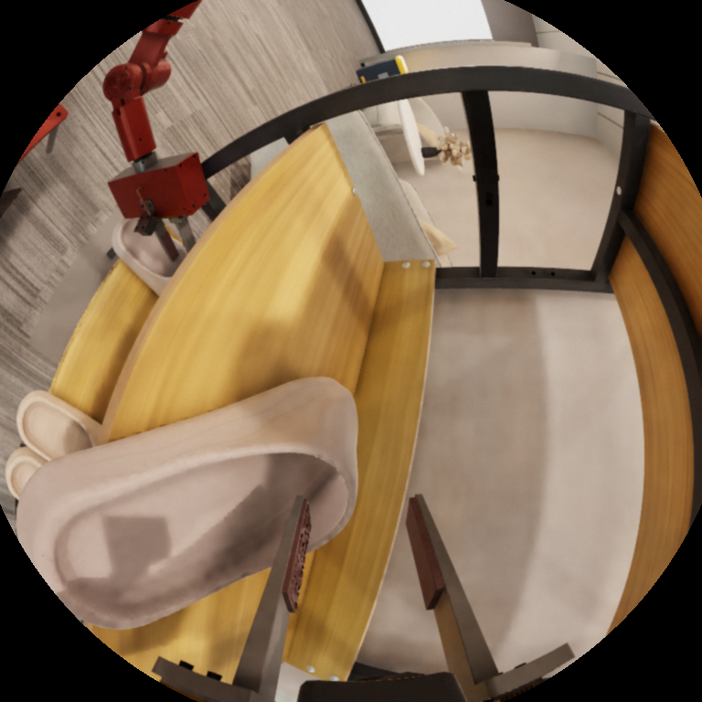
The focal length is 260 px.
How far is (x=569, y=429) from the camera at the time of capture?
23.3cm

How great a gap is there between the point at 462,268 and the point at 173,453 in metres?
0.401

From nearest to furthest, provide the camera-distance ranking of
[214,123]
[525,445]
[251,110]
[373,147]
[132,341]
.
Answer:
[525,445] → [132,341] → [373,147] → [214,123] → [251,110]

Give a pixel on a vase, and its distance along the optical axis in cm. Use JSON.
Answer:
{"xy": [427, 151], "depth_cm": 134.9}

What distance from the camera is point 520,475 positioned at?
23.6 centimetres

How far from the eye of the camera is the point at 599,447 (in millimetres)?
204

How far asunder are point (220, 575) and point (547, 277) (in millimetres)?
463

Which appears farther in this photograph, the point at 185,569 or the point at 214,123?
the point at 214,123

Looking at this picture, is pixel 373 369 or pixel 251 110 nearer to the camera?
pixel 373 369

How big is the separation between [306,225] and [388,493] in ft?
0.851

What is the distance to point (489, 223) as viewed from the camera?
0.257 metres

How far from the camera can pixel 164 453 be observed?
77mm

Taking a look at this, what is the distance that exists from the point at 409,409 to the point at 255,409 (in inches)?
7.22

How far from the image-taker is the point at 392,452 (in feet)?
0.842

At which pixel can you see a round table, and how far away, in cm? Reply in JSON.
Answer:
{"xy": [403, 107], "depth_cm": 96.6}

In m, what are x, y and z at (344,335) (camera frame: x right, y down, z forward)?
(-0.007, -0.017, 0.273)

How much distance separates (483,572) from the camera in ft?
0.637

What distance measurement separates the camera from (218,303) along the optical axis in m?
0.128

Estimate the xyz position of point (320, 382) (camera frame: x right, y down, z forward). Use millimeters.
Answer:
(-24, 24, 202)

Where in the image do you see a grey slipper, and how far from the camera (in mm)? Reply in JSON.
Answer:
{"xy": [147, 491], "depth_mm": 71}
